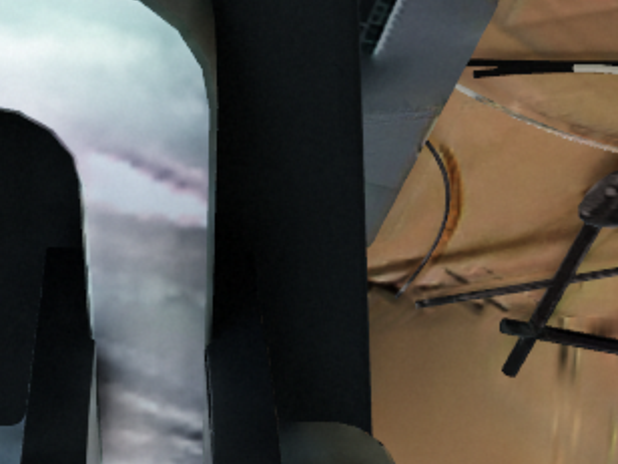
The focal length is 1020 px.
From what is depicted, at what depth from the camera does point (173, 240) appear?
106 mm

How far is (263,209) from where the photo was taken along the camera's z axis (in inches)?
5.13

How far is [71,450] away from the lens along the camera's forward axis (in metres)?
0.101

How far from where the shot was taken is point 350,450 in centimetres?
10.9

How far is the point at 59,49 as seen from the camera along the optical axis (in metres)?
0.092

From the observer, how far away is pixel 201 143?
0.099m

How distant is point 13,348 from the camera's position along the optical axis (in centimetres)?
14.2

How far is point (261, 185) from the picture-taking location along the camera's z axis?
128mm

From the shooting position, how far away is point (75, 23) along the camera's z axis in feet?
0.295
